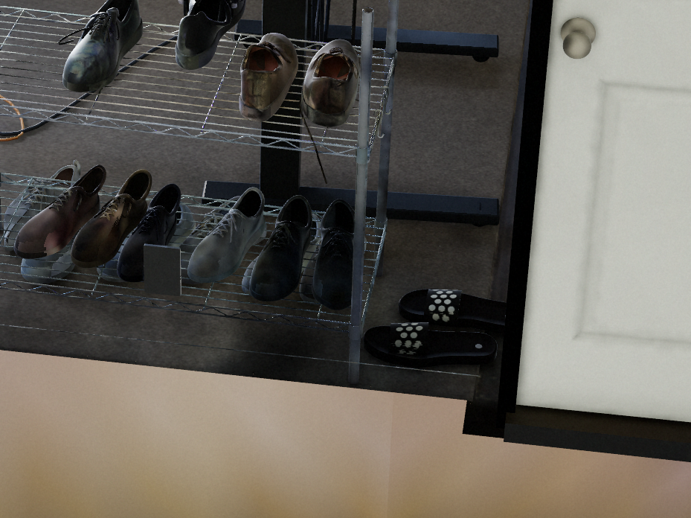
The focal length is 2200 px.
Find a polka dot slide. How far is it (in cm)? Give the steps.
Position in the image: (444, 347)
Edge pixels: (362, 344), (497, 344)
Apparent size = 497 − 362 = 135 px
Actual size ≈ 29.0 cm
Distance from the camera = focal length × actual size ÷ apparent size = 2200 × 29.0 ÷ 135 = 472.6 cm
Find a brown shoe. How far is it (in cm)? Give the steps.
Position in the image: (324, 107)
Edge pixels: (303, 84), (356, 97)
Apparent size = √((356 − 303)² + (97 − 84)²) = 55 px
Actual size ≈ 11.2 cm
Distance from the camera = focal length × actual size ÷ apparent size = 2200 × 11.2 ÷ 55 = 448.0 cm
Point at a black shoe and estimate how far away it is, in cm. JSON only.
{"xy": [215, 12], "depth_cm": 447.0}
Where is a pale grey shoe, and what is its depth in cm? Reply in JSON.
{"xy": [242, 230], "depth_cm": 470.4}
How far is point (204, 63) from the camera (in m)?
4.35
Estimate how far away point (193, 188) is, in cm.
523.1
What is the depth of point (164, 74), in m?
5.67
